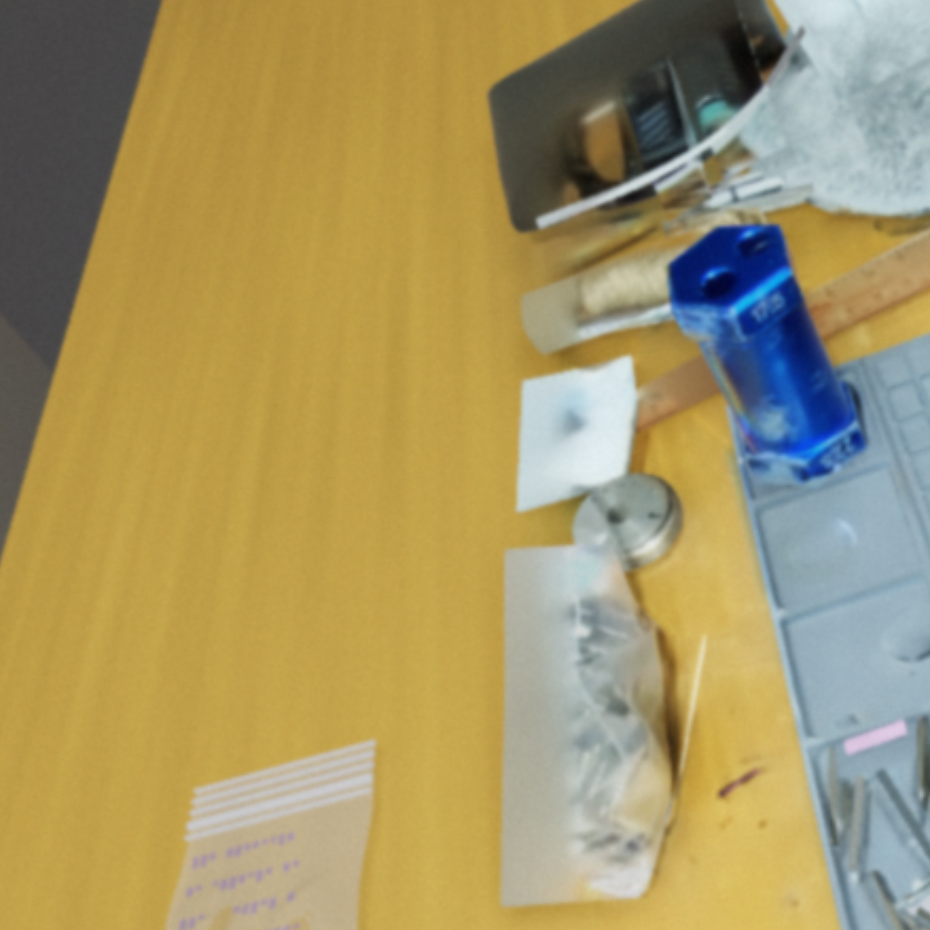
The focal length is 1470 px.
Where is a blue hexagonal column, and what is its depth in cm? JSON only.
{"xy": [719, 312], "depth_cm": 41.2}
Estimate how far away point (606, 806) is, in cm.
39.6
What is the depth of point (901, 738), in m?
0.384
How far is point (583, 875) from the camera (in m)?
0.388
